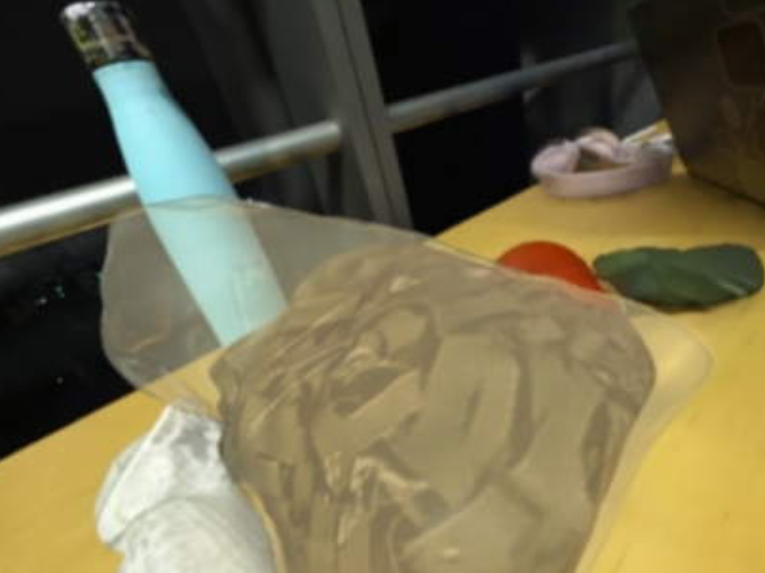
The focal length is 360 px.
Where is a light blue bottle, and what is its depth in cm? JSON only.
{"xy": [158, 167], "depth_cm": 24.4}
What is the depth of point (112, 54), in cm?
22.2
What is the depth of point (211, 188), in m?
0.263
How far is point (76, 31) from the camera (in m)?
0.216
